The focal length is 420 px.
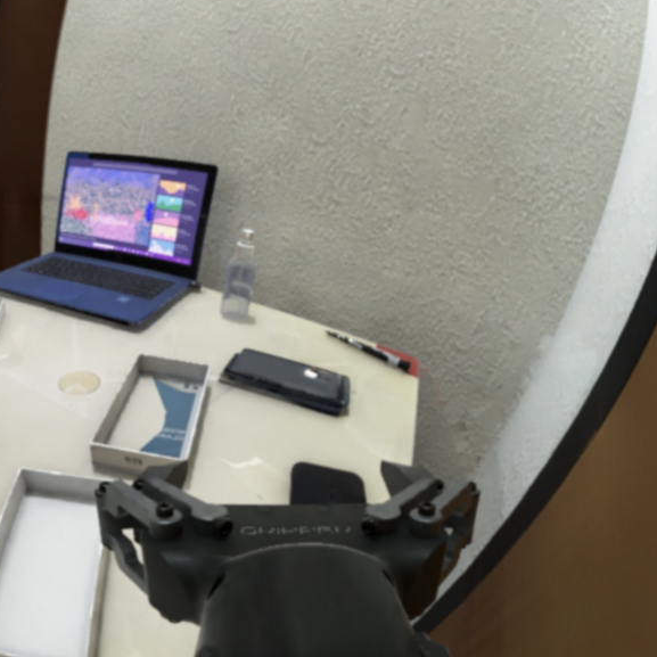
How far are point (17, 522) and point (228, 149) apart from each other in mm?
724

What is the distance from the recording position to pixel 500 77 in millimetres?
602

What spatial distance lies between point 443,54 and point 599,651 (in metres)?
0.81

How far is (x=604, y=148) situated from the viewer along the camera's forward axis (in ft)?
1.94

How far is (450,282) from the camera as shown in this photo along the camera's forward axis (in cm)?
74.6

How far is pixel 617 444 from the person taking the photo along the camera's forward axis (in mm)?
361

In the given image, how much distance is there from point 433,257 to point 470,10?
46.2 centimetres

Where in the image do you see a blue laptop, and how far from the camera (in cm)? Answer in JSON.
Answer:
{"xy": [103, 273], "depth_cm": 69.2}

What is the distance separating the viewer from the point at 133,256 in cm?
75.4

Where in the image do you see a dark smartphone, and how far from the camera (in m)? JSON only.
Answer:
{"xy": [318, 380], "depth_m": 0.543}

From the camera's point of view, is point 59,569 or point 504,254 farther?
point 504,254

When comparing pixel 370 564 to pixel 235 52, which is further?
pixel 235 52

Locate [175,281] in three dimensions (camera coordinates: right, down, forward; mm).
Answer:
(-272, -89, 730)

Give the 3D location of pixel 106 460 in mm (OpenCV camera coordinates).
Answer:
(-195, 115, 325)

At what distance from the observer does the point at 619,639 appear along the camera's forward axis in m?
0.21

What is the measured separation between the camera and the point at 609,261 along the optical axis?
21.66 inches

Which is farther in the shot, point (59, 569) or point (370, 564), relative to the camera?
point (59, 569)

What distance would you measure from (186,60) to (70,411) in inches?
28.29

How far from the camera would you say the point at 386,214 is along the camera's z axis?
28.99 inches
